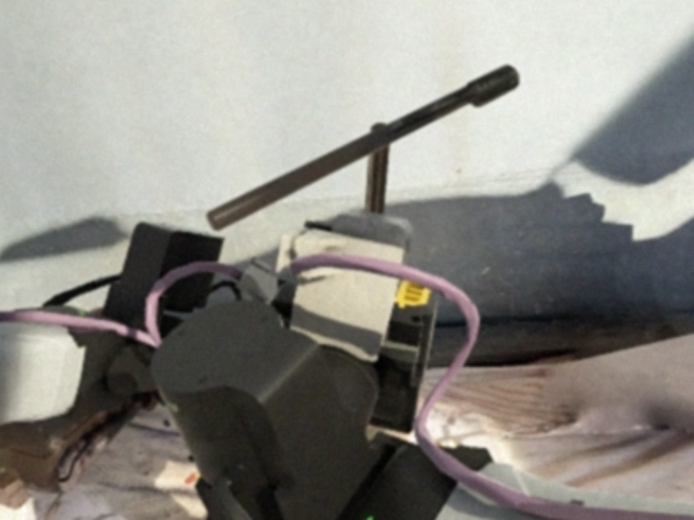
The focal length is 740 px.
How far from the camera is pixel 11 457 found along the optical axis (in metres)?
0.767

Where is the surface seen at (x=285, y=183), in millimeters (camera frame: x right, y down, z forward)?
(-29, -40, 380)

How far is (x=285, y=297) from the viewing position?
452 millimetres

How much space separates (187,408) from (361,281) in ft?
0.390

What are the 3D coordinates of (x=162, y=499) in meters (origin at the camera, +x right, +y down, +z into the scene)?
(-0.169, 0.222, 0.785)

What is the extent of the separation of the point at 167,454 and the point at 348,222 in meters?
0.497

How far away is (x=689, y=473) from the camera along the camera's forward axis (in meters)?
0.703

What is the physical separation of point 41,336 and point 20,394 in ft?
0.115

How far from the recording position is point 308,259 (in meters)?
0.362

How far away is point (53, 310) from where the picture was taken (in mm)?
571

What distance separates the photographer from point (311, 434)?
33.1cm

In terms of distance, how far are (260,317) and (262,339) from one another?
0.054 feet

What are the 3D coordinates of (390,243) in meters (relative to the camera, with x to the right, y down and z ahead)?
(0.025, -0.010, 0.407)

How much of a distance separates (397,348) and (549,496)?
6.19 inches

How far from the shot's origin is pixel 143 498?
79.1 cm

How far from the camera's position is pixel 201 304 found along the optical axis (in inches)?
24.76

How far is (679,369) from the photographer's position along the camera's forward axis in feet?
2.583
